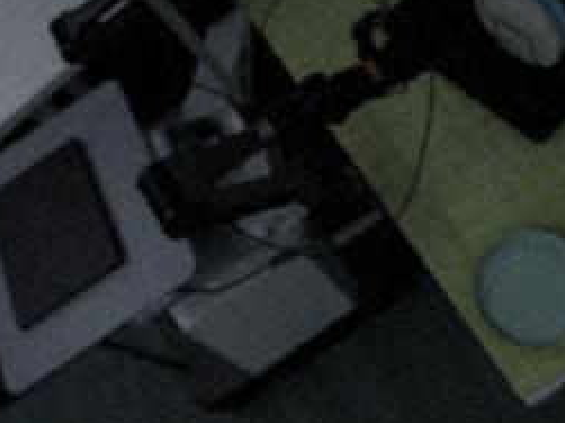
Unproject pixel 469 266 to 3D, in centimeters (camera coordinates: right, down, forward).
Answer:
(31.2, 9.1, 111.2)

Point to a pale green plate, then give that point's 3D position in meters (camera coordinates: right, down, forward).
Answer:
(548, 289), at (0.417, 0.121, 1.040)

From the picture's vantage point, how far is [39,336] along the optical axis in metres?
1.315

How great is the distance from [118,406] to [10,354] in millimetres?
869

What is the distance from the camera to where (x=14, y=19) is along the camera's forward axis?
1.759m

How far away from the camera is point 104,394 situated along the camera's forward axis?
216.6 cm

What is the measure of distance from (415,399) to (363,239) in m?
0.437

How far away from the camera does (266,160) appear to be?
54.44 inches

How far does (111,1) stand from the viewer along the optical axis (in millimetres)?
1341

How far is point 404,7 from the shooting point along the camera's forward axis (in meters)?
1.310

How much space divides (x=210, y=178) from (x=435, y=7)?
2.095ft

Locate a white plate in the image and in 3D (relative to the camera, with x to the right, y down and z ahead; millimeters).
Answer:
(512, 14), at (402, -344, 1115)

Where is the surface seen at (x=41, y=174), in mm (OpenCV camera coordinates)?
(-491, -81, 1425)

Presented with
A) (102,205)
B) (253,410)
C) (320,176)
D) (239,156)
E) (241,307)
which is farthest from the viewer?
(253,410)

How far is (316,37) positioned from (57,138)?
59.4 centimetres

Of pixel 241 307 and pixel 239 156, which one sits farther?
pixel 241 307

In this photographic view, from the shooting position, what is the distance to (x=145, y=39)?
2609 mm

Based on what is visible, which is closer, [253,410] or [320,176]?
[320,176]

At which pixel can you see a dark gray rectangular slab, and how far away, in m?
(55, 210), 1.378 m

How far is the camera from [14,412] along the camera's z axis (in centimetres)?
226.7
